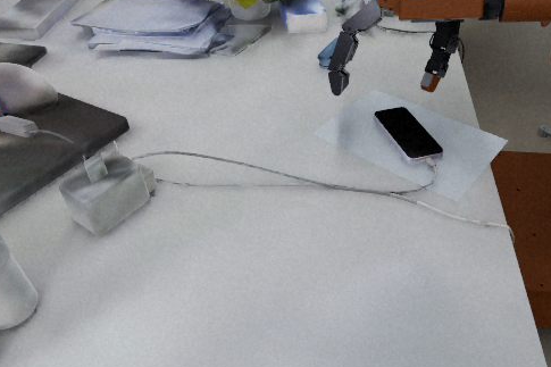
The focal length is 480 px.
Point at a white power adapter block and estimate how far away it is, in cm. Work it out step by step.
Location: (103, 198)
Endpoints: (71, 214), (139, 163)
Size in pixels = sqrt((139 - 71)^2 + (214 - 163)^2) = 85 px
Real size: about 11.8 cm
Distance from the camera = focal length * real size / size in pixels = 480 * 11.8 / 85 = 66.6 cm
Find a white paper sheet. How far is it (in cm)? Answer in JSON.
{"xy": [460, 174], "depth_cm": 80.7}
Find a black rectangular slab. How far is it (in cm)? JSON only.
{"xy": [394, 130], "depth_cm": 86.6}
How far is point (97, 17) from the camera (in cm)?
114.9
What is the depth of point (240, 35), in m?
1.160
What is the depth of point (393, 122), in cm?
88.5
